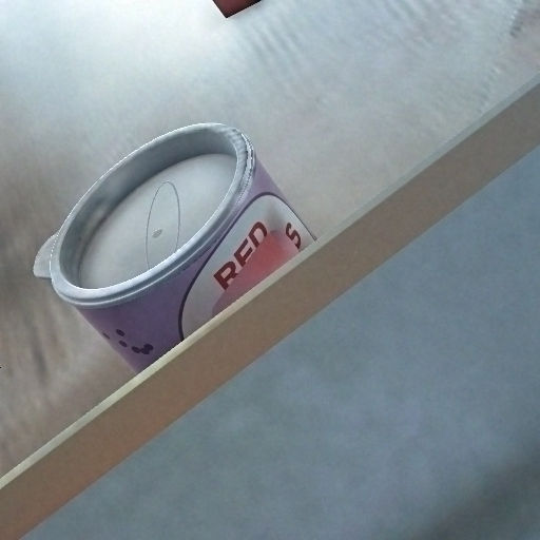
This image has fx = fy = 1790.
Let me know the depth of pixel (43, 281). Estimated at 0.624 m.
depth of pixel (207, 36) Somewhere near 0.686 m.
How much more distant from the viewpoint is pixel (43, 135) than pixel (84, 227)? About 0.183 m.
